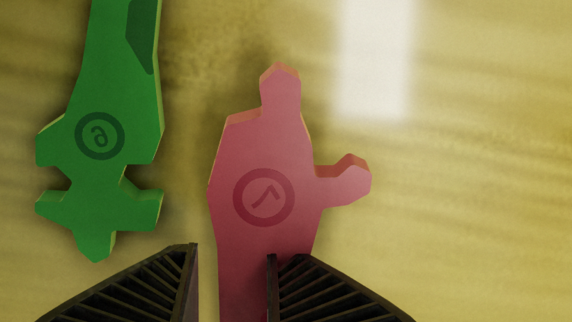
Checking: how far is the surface at (x=251, y=210) from the surface at (x=114, y=148) (centimetres)? Tell me briefly. Roughly 4.7 cm in a straight line.
Checking: how far is the surface at (x=349, y=182) from the surface at (x=237, y=157) (centimetres)? Tell me briefly. Roughly 2.0 cm in a straight line.
Checking: how far is the surface at (x=317, y=166) from the surface at (x=110, y=74) (centimetres)? Tell me briefly. Roughly 5.3 cm in a straight line.
